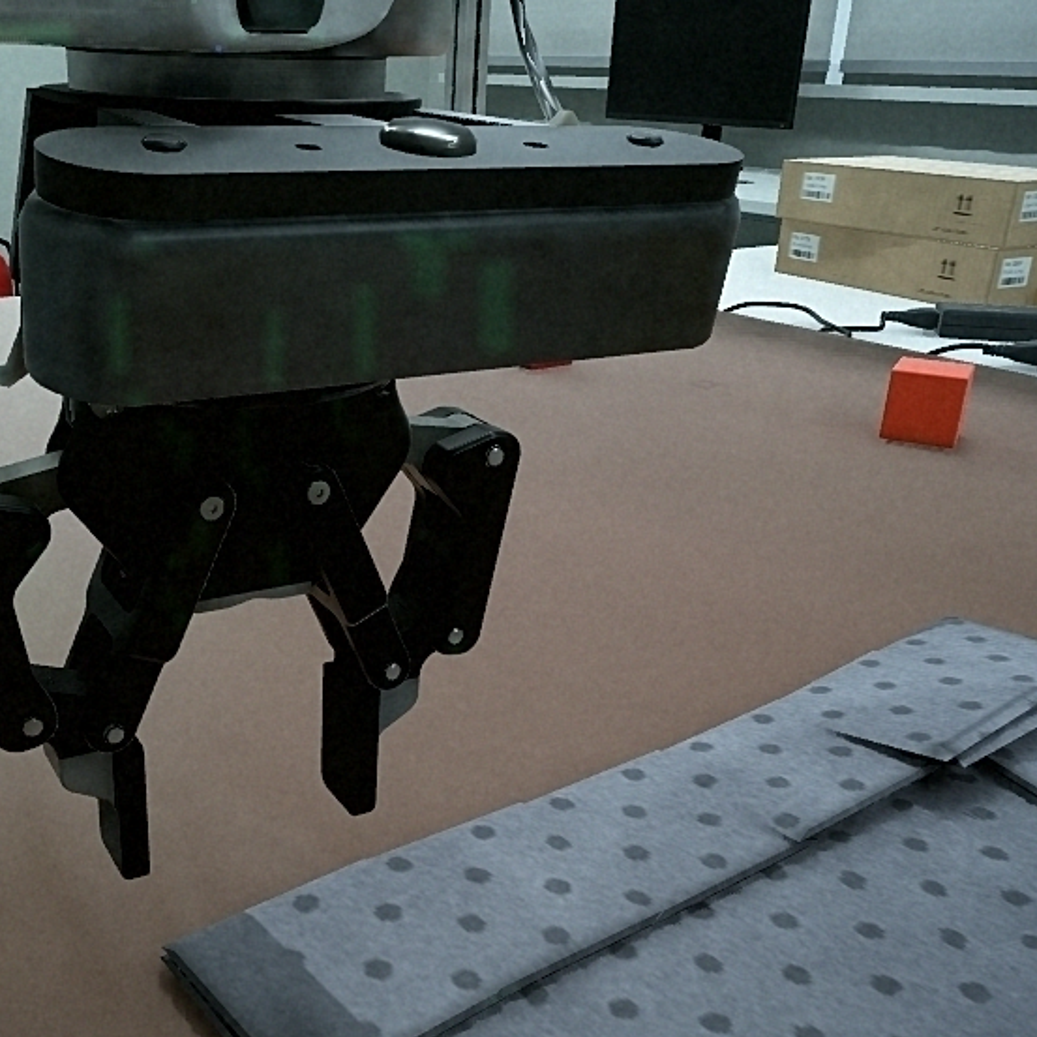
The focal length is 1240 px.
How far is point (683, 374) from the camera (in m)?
1.100
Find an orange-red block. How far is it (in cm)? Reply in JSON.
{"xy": [919, 411], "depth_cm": 89.7}
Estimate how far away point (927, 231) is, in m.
1.518
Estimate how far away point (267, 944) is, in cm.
36.4
